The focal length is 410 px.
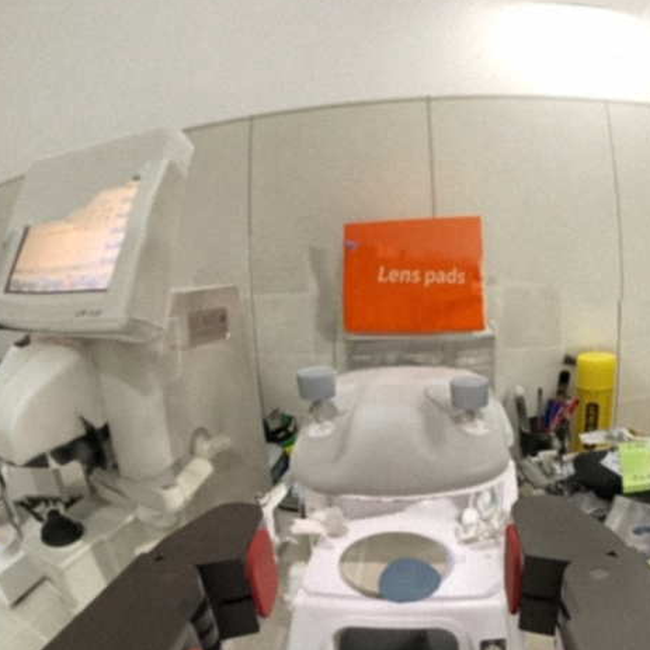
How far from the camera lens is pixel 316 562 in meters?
0.275

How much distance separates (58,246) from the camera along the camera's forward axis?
0.294 meters

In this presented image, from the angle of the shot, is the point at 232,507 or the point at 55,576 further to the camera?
the point at 55,576

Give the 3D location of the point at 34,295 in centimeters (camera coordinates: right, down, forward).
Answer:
(-23.6, -1.4, 27.9)

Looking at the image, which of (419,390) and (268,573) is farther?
(419,390)

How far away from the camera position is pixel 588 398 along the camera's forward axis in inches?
20.03

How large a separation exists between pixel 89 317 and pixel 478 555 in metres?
0.312

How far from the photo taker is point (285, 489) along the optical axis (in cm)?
28.3

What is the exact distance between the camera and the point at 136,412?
30.3cm

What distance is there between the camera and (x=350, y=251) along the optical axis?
562 millimetres

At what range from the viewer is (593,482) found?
321mm

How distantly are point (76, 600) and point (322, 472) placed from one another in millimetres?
249

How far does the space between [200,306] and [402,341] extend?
281 millimetres

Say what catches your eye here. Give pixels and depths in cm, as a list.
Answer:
- orange box (419, 261): 52.6 cm

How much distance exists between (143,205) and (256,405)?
0.257 m

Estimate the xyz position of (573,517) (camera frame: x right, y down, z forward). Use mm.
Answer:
(88, 77, 125)

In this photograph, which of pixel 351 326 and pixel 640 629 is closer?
pixel 640 629

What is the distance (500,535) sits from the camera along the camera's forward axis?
0.260 meters
